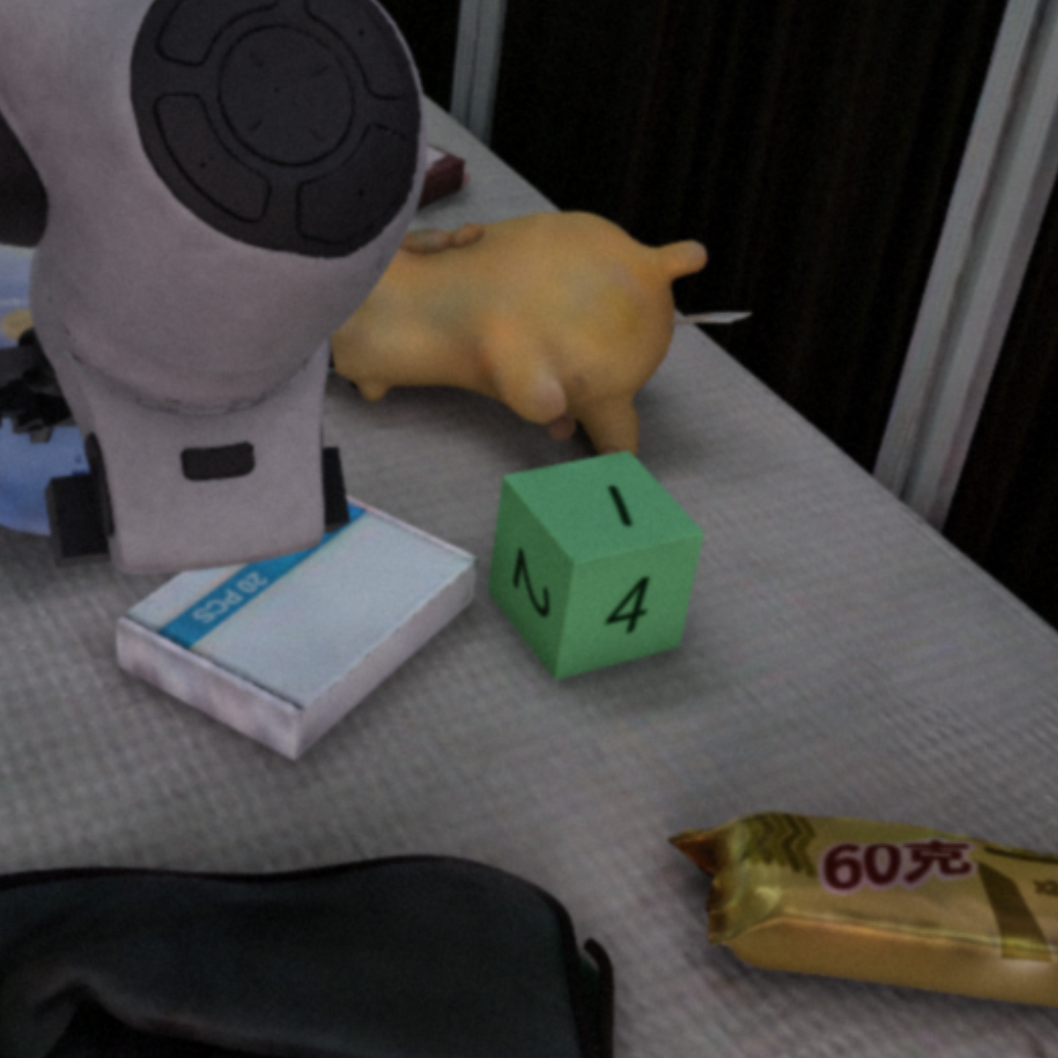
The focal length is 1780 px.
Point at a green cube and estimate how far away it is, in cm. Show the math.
Pixel: (574, 556)
Opposite edges: (576, 461), (616, 663)
Size in pixels = sqrt((616 - 576)^2 + (663 - 461)^2) = 206 px
Real size ≈ 9.2 cm
Depth = focal length * real size / size in pixels = 1780 * 9.2 / 206 = 79.5 cm
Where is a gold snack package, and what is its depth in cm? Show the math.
Pixel: (846, 916)
Opposite edges: (917, 988), (938, 831)
Size in pixels = sqrt((938 - 917)^2 + (988 - 831)^2) = 158 px
Real size ≈ 6.2 cm
Depth = focal length * real size / size in pixels = 1780 * 6.2 / 158 = 69.8 cm
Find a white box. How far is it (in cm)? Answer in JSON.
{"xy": [362, 601], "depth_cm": 76.2}
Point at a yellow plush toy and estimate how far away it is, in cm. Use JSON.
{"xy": [517, 311], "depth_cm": 88.3}
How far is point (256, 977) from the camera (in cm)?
57.4
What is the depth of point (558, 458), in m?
0.92
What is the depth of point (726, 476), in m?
0.93
